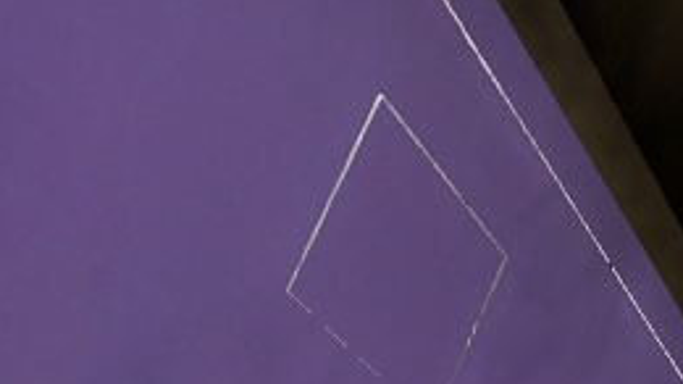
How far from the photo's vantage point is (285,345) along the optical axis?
443mm

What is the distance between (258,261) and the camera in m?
0.425

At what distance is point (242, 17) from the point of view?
1.312 ft

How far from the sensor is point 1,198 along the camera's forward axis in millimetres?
337

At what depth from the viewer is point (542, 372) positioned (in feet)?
1.960

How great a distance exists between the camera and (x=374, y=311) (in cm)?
48.2

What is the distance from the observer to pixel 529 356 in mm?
585

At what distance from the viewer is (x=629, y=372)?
2.209ft

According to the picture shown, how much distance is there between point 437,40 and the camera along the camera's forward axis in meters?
0.485

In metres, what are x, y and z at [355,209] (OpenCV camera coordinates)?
(0.005, 0.006, 0.463)

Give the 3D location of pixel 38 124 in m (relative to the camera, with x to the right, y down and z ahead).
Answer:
(-0.076, -0.017, 0.343)

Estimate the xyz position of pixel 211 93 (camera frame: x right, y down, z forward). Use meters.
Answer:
(-0.037, -0.028, 0.394)

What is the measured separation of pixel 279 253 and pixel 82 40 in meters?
0.111
